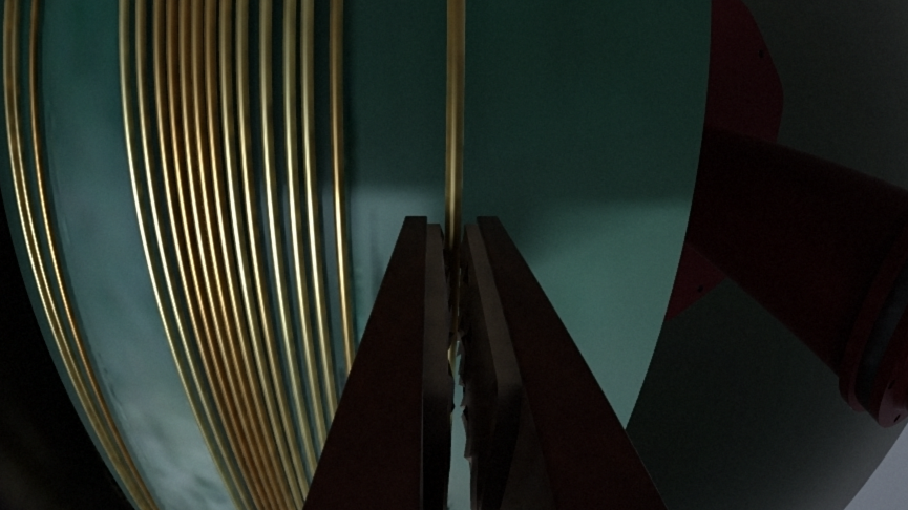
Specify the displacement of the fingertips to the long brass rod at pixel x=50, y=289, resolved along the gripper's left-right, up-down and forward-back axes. Left: 115 mm, down: 17 mm and forward: 16 mm.
